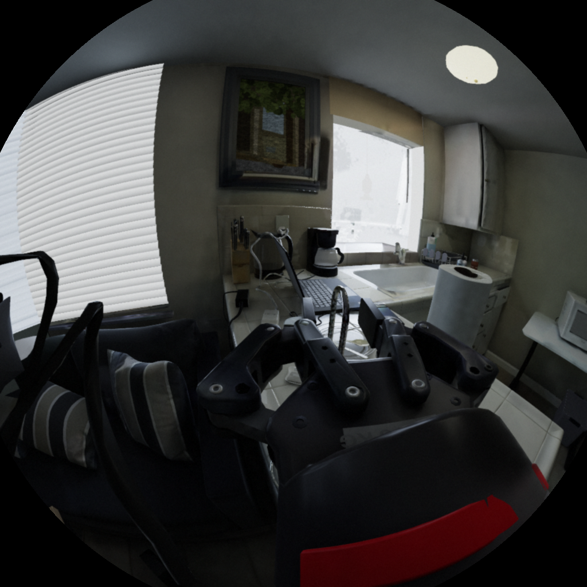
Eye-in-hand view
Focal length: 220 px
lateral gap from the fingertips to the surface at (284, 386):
Left: 5 centimetres.
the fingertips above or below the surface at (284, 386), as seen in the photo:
Above.
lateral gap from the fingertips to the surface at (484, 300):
Right: 21 centimetres.
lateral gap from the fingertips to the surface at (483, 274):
Right: 24 centimetres.
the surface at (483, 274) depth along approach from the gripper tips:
8 centimetres.
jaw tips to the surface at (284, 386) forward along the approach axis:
19 centimetres.
